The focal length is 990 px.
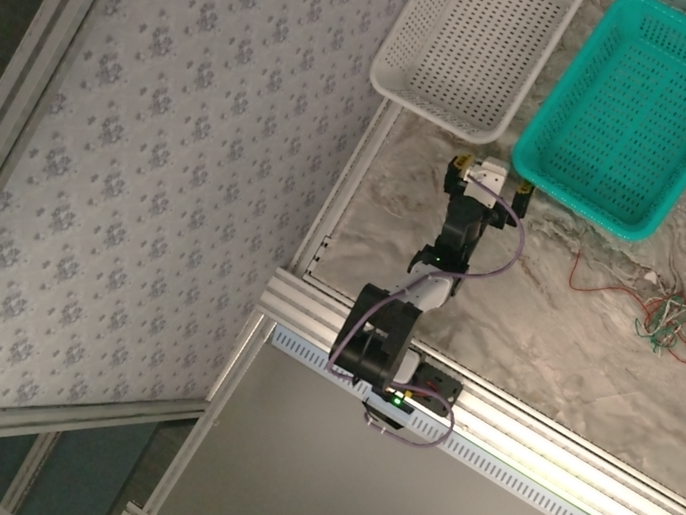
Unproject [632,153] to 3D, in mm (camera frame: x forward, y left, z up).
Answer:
(1702, -496, 179)

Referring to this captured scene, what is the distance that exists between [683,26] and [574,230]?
376 millimetres

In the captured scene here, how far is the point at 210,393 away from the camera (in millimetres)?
1846

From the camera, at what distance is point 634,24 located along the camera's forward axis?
169.4 centimetres

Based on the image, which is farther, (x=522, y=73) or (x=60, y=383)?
(x=522, y=73)

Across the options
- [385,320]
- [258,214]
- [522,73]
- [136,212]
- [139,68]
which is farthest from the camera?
[522,73]

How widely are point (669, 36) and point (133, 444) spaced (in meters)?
1.232

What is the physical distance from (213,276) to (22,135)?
67.9 centimetres

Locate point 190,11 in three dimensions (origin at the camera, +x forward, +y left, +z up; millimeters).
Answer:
(1147, 177, 286)

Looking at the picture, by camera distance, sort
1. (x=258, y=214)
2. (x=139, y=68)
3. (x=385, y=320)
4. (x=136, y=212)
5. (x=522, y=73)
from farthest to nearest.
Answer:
(x=522, y=73), (x=258, y=214), (x=385, y=320), (x=136, y=212), (x=139, y=68)

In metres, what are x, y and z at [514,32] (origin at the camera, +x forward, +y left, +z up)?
(1.777, -0.307, 0.403)

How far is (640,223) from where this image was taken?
5.410ft

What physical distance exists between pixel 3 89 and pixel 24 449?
1.220m

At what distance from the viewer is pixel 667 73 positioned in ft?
5.586

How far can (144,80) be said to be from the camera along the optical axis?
3.723ft

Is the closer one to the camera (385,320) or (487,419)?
(385,320)

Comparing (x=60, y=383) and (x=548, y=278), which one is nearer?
(x=60, y=383)

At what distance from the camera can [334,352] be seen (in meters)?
1.360

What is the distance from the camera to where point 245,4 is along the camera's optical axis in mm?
1250

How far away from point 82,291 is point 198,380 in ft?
1.839

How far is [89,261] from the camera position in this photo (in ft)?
4.038

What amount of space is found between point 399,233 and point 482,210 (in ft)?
0.925

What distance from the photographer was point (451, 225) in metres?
1.521
